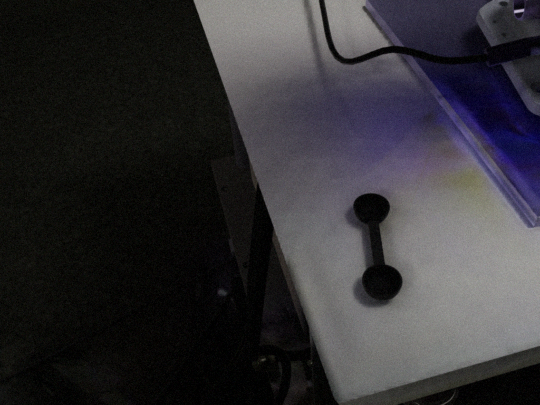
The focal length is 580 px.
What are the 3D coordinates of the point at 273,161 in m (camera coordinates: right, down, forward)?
(0.003, -0.033, 0.465)

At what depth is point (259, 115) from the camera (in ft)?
1.666

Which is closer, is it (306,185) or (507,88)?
(306,185)

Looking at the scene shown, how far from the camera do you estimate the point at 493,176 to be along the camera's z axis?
1.423 feet

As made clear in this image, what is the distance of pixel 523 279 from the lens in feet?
1.210

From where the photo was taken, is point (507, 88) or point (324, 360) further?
point (507, 88)

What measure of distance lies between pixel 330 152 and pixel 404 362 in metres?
0.189

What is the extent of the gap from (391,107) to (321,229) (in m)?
0.150

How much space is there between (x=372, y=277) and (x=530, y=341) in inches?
3.90

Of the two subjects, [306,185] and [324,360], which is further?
[306,185]

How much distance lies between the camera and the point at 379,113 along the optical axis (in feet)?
1.629

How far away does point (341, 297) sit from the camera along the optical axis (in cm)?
37.1

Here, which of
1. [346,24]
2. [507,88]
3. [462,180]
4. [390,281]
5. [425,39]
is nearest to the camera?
[390,281]

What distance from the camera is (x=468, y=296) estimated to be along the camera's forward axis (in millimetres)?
364

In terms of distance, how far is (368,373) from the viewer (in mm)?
334

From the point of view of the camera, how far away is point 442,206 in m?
0.417

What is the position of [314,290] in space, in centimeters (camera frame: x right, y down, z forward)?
(2.8, 5.7, 37.6)

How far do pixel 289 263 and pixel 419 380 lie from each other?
4.43 inches

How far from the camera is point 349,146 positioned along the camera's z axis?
0.470 m

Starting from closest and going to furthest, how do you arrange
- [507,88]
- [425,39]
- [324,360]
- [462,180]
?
[324,360], [462,180], [507,88], [425,39]

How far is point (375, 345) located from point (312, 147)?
0.603 ft

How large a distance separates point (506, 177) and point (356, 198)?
10.8 cm

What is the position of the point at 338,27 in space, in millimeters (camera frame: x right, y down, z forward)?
(71, -181, 599)
